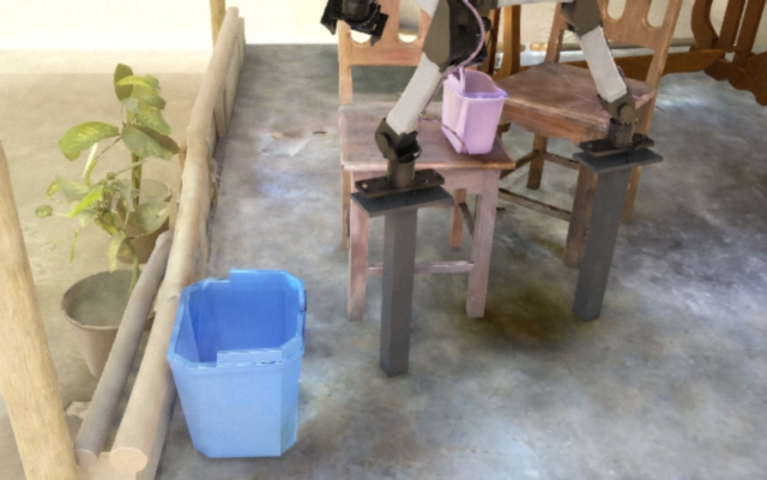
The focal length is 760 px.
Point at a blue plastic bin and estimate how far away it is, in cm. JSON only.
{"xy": [236, 331], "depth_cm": 188.4}
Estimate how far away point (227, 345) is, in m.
1.897
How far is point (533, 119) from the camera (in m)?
2.333
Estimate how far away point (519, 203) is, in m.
2.485
